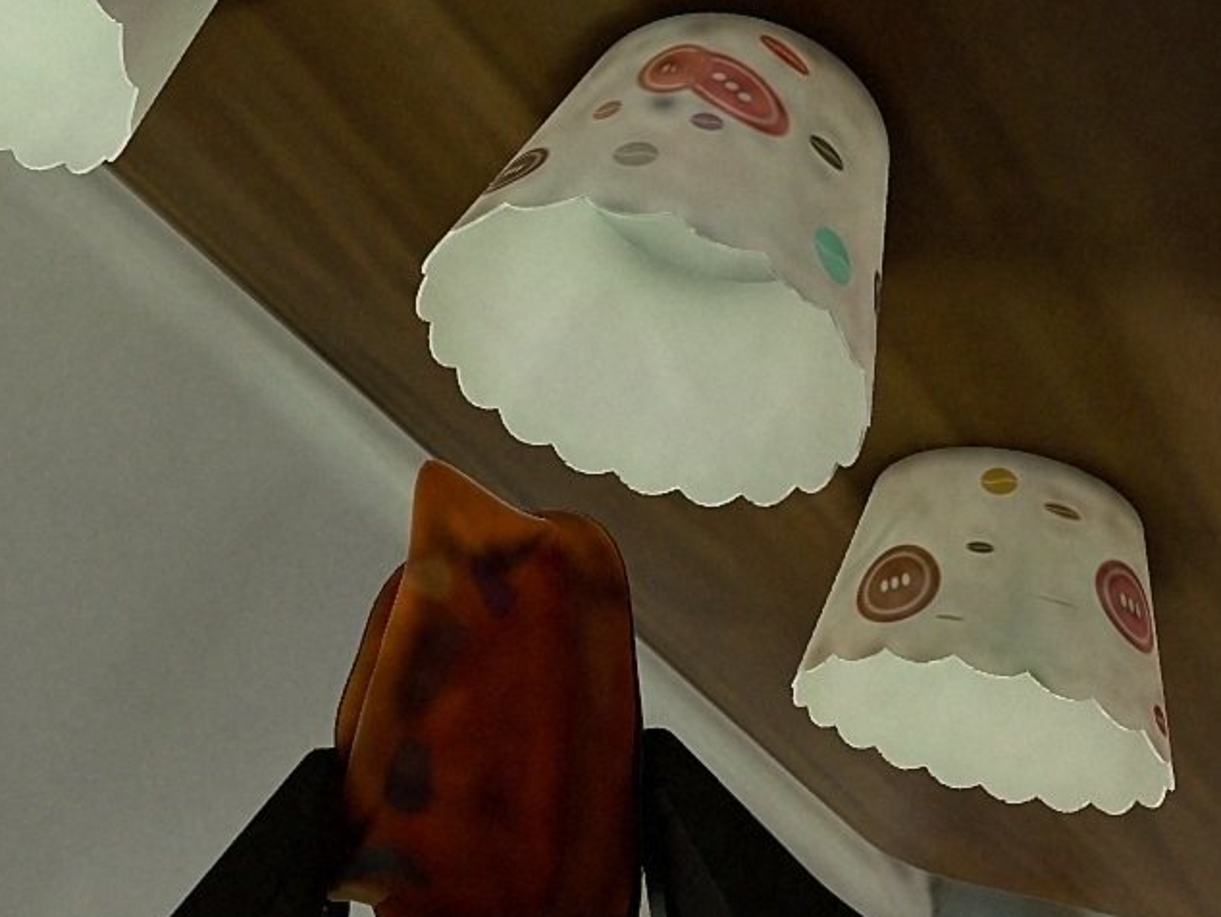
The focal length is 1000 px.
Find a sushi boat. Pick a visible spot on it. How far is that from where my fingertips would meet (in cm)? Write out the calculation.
Where the fingertips would meet: at (492, 785), depth ≈ 10.5 cm
Sushi boat: at (478, 654), depth ≈ 9.7 cm
Forward = object depth − fingertip depth = 9.7 − 10.5 = -0.8 cm
Right of the fingertips ≈ -0.1 cm
Down from the fingertips ≈ -1.6 cm
Straight-line distance = √(forward² + right² + down²) = √((-0.8)² + (-0.1)² + (-1.6)²) = 1.8 cm
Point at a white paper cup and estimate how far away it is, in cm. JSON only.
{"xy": [961, 567], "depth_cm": 16.8}
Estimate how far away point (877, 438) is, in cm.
19.5
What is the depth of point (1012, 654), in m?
0.155
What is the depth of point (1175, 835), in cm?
28.6
